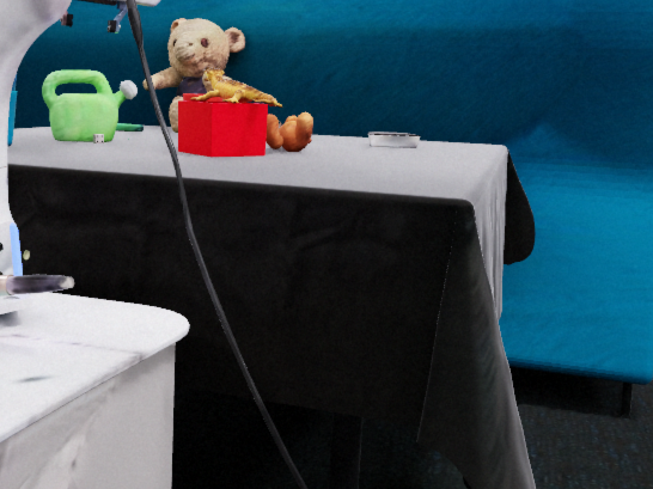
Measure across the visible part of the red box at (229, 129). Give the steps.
Physical span ~ 13.9 cm
Edges: (178, 128), (266, 131)
Apparent span = sqrt((266 - 178)**2 + (131 - 128)**2) = 88 px
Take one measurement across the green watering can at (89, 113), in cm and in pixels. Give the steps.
Physical span ~ 12.4 cm
Edges: (89, 70), (89, 141)
Apparent span = 141 - 70 = 71 px
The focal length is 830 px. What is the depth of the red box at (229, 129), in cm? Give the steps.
Distance = focal length * physical span / apparent span = 830 * 13.9 / 88 = 131.1 cm
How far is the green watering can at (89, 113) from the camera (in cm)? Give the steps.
Distance = focal length * physical span / apparent span = 830 * 12.4 / 71 = 145.0 cm
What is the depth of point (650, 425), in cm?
173.9
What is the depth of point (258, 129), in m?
1.276
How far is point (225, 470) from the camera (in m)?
1.468
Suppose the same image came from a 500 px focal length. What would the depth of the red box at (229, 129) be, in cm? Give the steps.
Distance = focal length * physical span / apparent span = 500 * 13.9 / 88 = 79.0 cm
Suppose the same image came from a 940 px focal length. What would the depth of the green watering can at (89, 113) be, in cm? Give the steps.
Distance = focal length * physical span / apparent span = 940 * 12.4 / 71 = 164.2 cm
